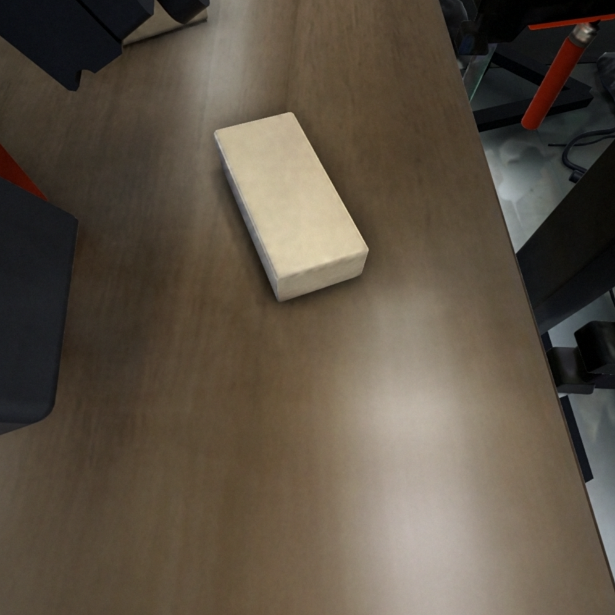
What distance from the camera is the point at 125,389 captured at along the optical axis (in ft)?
0.34

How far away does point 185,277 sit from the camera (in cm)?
11.7

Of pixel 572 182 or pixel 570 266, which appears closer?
pixel 570 266

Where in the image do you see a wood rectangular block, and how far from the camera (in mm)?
[318,241], 105 mm

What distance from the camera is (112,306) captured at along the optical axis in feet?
0.37

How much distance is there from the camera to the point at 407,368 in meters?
0.11

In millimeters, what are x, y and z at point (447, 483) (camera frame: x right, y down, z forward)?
(35, 44, 94)

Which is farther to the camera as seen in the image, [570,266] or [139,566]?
[570,266]

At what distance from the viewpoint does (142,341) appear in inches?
4.25

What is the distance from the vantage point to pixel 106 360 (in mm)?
105

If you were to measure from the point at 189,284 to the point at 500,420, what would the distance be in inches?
3.82

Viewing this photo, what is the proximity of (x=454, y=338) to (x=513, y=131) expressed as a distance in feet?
4.34

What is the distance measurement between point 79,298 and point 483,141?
4.230ft

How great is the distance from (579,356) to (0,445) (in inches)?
8.71

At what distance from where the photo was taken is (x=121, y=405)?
10.0 cm

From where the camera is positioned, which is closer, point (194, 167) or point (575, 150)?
point (194, 167)

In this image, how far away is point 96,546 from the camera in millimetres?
87

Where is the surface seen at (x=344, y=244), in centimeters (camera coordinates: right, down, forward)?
(1.0, -1.8, 10.5)
